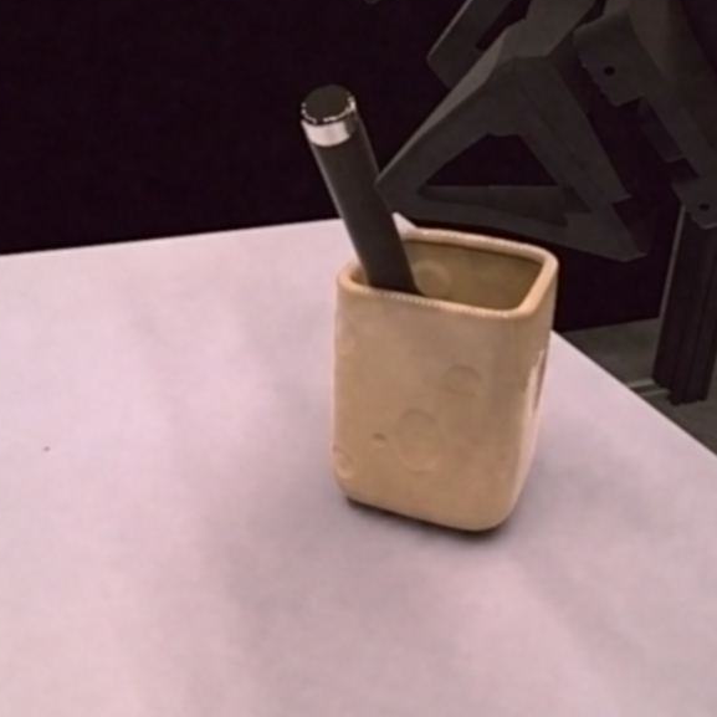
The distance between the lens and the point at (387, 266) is 34 centimetres.
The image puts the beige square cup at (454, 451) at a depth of 37 centimetres.
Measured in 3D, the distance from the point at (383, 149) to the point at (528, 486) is 118 centimetres.
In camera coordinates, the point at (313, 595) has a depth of 36 centimetres.
